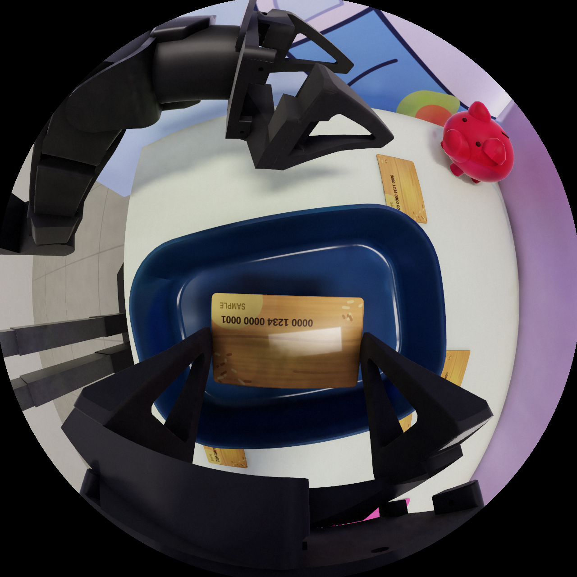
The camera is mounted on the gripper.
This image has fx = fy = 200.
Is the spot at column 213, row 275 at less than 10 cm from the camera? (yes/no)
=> No.
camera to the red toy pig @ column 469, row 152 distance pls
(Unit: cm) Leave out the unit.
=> 13.0
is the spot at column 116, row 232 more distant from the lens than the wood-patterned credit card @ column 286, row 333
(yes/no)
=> Yes.
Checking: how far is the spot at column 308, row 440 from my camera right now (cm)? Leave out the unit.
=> 12.7
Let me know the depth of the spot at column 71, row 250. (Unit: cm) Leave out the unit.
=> 20.0
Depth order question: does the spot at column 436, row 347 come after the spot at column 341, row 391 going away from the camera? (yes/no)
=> No.
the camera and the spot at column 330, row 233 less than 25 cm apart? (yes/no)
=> Yes.
